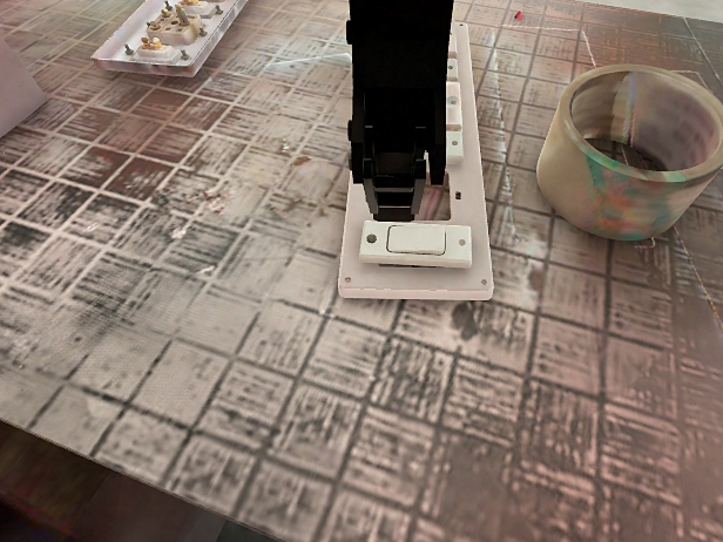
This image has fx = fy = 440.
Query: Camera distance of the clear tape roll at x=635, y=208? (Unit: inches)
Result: 8.4 inches
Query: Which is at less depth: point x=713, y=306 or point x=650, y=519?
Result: Point x=650, y=519
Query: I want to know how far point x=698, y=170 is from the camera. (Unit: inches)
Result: 7.6 inches
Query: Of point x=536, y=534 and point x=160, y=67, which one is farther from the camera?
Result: Point x=160, y=67
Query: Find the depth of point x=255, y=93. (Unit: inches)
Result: 13.0 inches
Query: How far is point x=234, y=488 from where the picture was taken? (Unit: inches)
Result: 7.7 inches
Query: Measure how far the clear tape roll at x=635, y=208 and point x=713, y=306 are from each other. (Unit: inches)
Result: 2.5 inches
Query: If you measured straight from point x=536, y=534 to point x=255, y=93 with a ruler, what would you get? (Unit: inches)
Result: 12.5 inches
